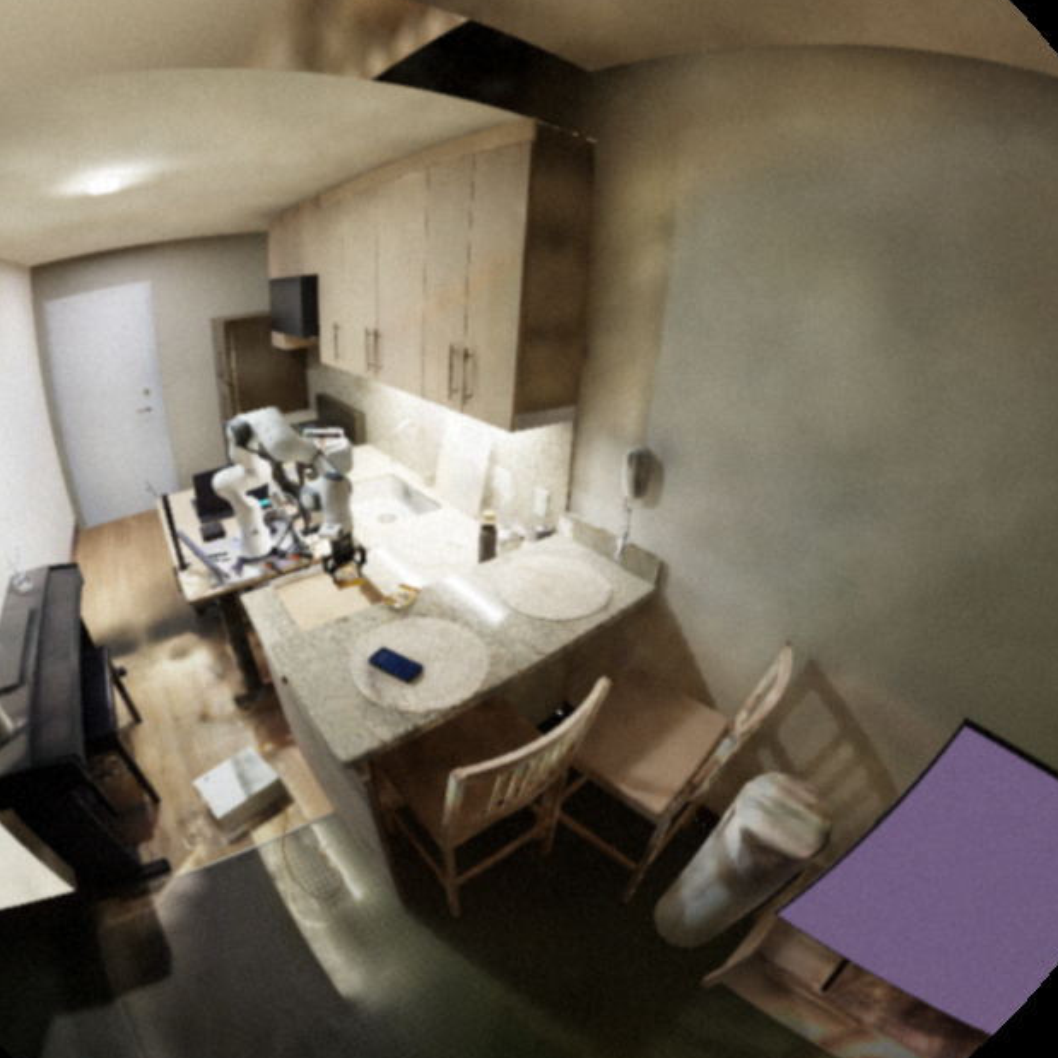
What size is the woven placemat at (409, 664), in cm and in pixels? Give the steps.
Actual span: about 38.0 cm
Endpoints: (349, 664), (488, 664)
Span in the image = 488 - 349 = 139 px
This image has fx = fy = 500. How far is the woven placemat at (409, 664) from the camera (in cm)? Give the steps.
Distance = focal length * actual span / span in the image = 500 * 38.0 / 139 = 136.7 cm
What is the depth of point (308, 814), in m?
1.727
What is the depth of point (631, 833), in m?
1.714
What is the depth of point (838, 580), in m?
1.151
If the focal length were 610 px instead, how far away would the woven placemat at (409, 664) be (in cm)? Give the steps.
Distance = focal length * actual span / span in the image = 610 * 38.0 / 139 = 166.8 cm
